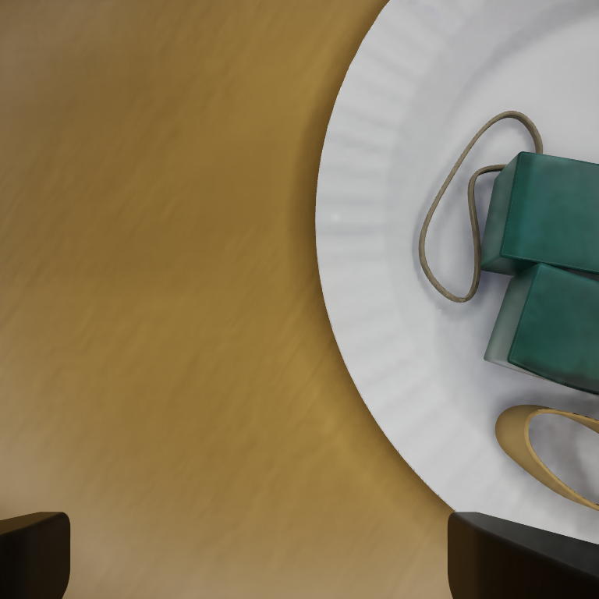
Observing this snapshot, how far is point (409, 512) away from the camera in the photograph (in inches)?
7.24

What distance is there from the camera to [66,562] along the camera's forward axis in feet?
0.271

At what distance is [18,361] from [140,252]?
0.054 metres

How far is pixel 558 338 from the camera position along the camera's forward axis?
0.502ft

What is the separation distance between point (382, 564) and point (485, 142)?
0.139m

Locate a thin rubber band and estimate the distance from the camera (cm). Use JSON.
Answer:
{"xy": [534, 130], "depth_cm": 18.8}

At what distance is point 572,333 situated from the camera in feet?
0.501

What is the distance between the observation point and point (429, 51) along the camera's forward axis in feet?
0.597

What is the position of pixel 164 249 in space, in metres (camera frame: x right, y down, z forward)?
(-0.045, -0.017, 0.195)

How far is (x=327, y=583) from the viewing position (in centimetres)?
18.3

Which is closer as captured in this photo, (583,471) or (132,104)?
(583,471)

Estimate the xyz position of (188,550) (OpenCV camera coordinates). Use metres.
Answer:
(-0.035, 0.079, 0.185)

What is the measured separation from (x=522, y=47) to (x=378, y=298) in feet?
0.323

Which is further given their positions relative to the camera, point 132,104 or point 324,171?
point 132,104

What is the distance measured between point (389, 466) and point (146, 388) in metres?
0.082

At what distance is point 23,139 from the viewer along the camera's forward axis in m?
0.200

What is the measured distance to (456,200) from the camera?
0.191 metres
